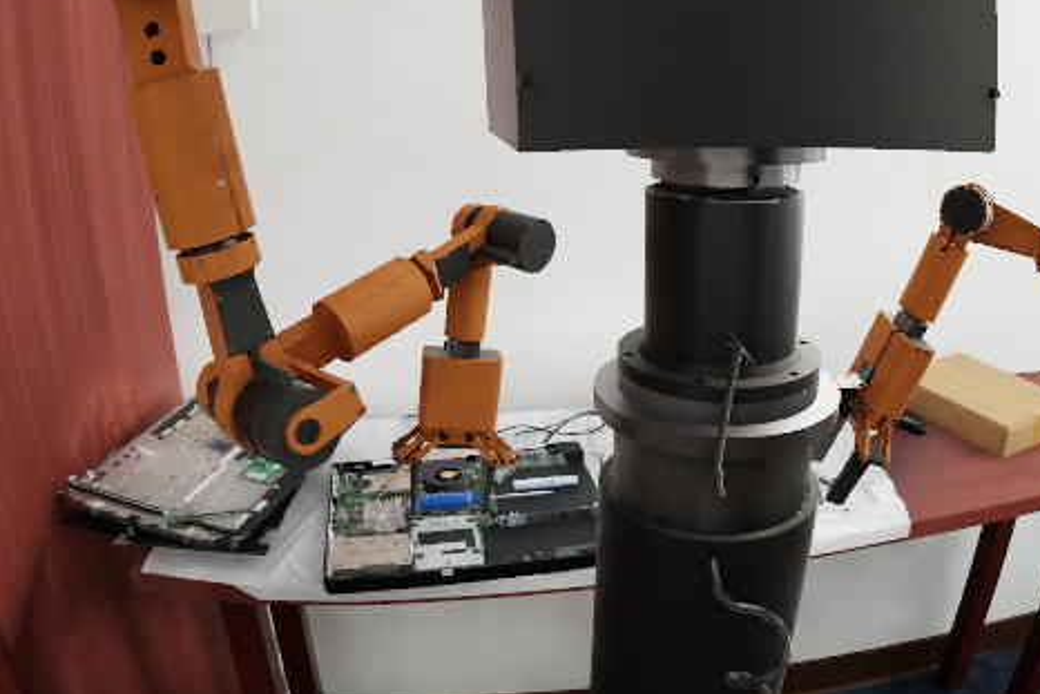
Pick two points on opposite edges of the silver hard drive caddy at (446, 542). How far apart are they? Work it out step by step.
Real size ≈ 7.4 cm
Edges: (413, 546), (479, 539)
Size in pixels = √((479 - 413)² + (546 - 539)²) = 66 px
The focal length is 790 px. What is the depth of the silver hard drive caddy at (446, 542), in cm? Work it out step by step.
Depth = focal length · real size / size in pixels = 790 · 7.4 / 66 = 88.6 cm
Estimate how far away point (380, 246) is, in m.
1.206
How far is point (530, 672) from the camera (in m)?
1.470
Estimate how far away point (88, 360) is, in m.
0.996
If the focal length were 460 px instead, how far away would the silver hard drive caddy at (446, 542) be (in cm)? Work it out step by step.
Depth = focal length · real size / size in pixels = 460 · 7.4 / 66 = 51.6 cm
